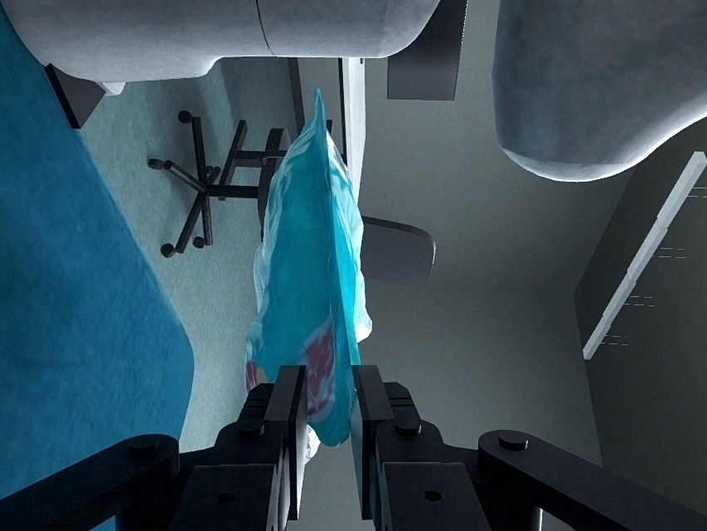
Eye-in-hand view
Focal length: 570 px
[request] How far is the snack bag at [320, 326] from me, looking through this camera? Use m. Roughly is fine. Number only.
[reply] 0.17
[request] Is the spot at pixel [567, 83] or the spot at pixel [357, 422] the nearer one?
[reply] spot at pixel [357, 422]
[request] How far away does the spot at pixel [289, 288] sit from the point where this was shot? Use m. Roughly is fine. Number only.
[reply] 0.18
